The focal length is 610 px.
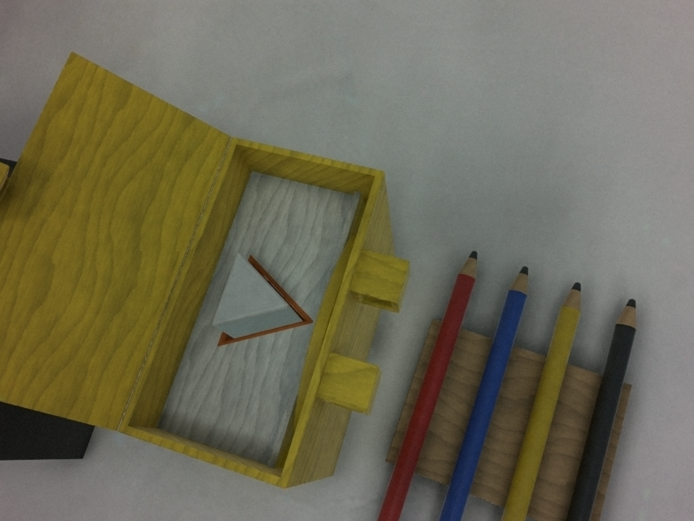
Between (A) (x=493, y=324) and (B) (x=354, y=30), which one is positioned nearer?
(A) (x=493, y=324)

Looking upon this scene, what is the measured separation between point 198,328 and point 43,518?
0.141 meters

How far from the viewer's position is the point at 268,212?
0.218 metres

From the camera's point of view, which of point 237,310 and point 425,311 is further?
point 425,311

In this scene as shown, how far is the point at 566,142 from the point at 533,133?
0.054 feet

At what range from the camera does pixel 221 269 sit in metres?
0.214

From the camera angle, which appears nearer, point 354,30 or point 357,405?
point 357,405

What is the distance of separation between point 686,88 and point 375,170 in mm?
197

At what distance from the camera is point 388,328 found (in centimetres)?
28.0

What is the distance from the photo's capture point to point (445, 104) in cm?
31.1

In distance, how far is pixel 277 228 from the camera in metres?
0.216

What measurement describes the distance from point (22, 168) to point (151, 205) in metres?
0.037

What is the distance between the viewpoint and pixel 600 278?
27.6cm

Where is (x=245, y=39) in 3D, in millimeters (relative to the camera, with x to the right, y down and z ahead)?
(-57, -123, 338)

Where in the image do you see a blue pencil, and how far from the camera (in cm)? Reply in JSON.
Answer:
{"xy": [495, 362], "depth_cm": 25.3}

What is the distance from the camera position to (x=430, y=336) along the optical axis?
266mm

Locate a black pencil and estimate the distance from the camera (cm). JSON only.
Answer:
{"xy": [592, 471], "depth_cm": 23.7}

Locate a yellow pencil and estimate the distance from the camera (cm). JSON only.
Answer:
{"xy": [563, 346], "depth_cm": 25.2}

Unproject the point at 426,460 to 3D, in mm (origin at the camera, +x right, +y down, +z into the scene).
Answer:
(33, 83, 251)

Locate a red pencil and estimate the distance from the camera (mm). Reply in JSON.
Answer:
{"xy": [401, 485], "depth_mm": 243}

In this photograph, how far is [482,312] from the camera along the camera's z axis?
0.277m
